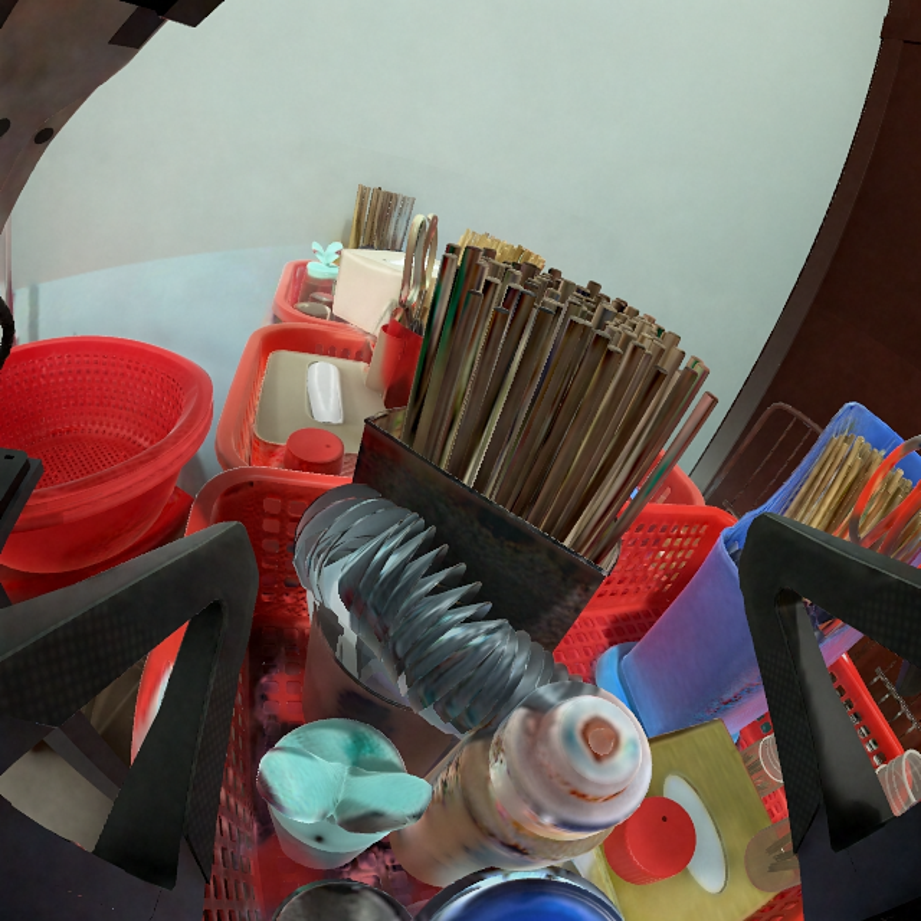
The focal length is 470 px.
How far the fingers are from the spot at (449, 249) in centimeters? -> 12.8 cm
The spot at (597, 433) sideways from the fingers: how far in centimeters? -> right: 3.9 cm
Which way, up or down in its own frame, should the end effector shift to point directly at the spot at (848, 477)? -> down
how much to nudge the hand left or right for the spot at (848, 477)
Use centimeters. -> right: 24.9 cm
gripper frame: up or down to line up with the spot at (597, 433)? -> down
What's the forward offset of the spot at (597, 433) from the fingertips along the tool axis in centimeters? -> 8.0 cm
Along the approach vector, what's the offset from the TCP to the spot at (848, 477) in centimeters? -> 14.1 cm
